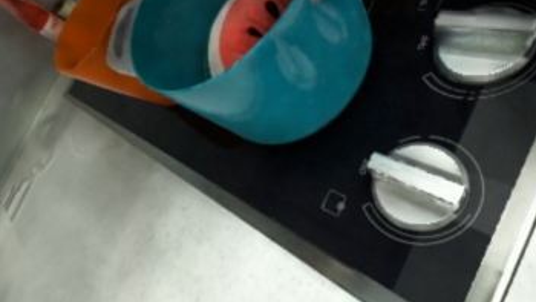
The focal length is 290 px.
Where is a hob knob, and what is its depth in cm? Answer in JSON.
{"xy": [431, 193], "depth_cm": 11.7}
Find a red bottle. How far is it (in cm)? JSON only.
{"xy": [16, 6], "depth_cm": 31.7}
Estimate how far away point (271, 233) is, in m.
0.171
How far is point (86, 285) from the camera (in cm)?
25.0
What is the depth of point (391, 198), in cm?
13.7
